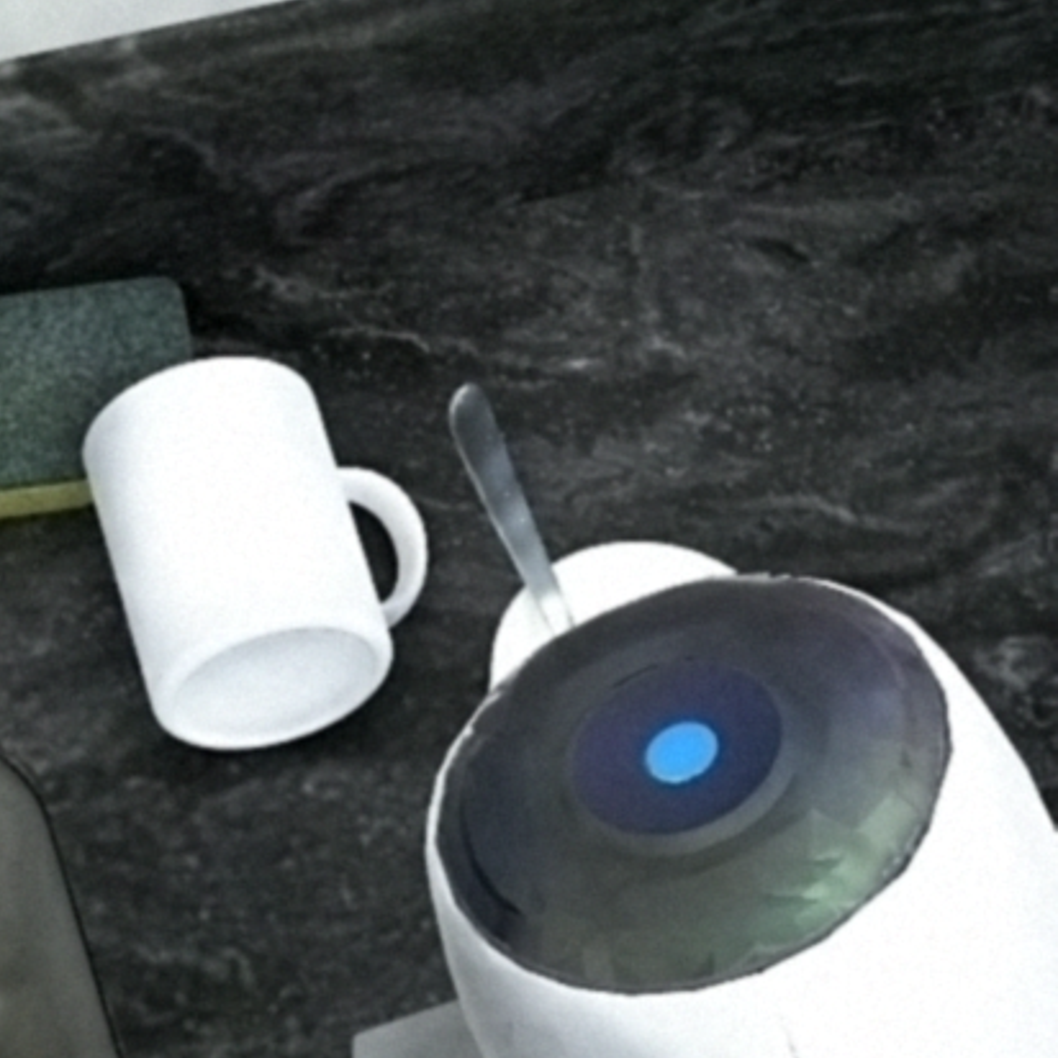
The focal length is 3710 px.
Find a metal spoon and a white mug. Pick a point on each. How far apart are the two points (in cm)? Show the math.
Metal spoon: at (535, 573), depth ≈ 95.5 cm
White mug: at (242, 612), depth ≈ 98.3 cm
Gap in the image plane ≈ 7.6 cm
Depth gap = 98.3 - 95.5 = 2.8 cm
Straight-line distance = sqrt(gap in the image plane^2 + depth gap^2) = sqrt(7.6^2 + 2.8^2) = 8.1 cm
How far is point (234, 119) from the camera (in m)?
1.070
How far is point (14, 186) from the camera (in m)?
1.066
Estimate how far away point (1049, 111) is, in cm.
117.2
